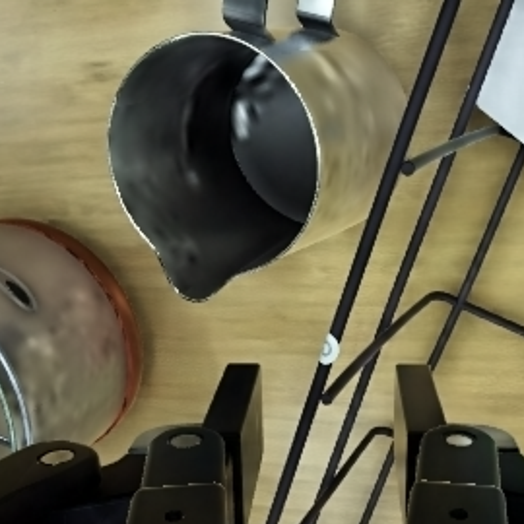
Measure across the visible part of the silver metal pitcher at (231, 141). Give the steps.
True span ≈ 10.4 cm
Opposite edges: (118, 199), (388, 62)
Span in the image = √((388 - 118)² + (199 - 62)²) = 303 px
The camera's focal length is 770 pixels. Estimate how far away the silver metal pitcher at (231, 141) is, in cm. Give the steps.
Depth = focal length × true span / span in the image = 770 × 10.4 / 303 = 26.4 cm
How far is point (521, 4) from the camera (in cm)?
22.3
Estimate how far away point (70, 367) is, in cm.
30.6
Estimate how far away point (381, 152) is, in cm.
25.5
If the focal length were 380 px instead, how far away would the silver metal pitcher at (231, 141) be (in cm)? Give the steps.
Depth = focal length × true span / span in the image = 380 × 10.4 / 303 = 13.0 cm
